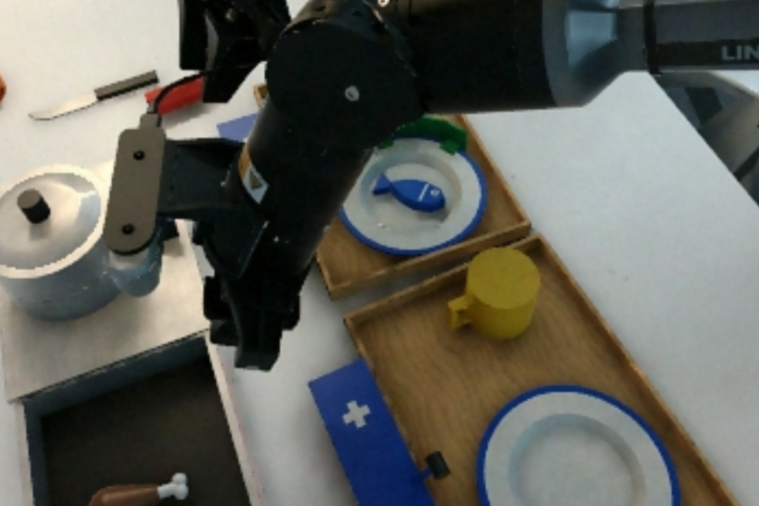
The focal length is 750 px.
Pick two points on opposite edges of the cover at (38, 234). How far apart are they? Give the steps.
Real size ≈ 9.8 cm
Edges: (35, 302), (43, 166)
Size in pixels = √((43 - 35)² + (302 - 166)²) = 136 px
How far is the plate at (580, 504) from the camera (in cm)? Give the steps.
Real size ≈ 12.5 cm
Edges: (476, 488), (680, 488)
Size in pixels = 680 - 476 = 204 px
Depth = focal length × real size / size in pixels = 750 × 12.5 / 204 = 46.0 cm
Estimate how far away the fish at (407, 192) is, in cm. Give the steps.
Real size ≈ 6.1 cm
Edges: (374, 186), (445, 200)
Size in pixels = √((445 - 374)² + (200 - 186)²) = 72 px
Depth = focal length × real size / size in pixels = 750 × 6.1 / 72 = 63.5 cm
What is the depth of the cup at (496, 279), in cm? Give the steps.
Real size ≈ 6.5 cm
Edges: (483, 334), (504, 247)
Size in pixels = √((504 - 483)² + (334 - 247)²) = 89 px
Depth = focal length × real size / size in pixels = 750 × 6.5 / 89 = 54.8 cm
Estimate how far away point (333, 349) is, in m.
0.55
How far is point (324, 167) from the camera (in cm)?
33.1
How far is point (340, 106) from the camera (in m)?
0.29
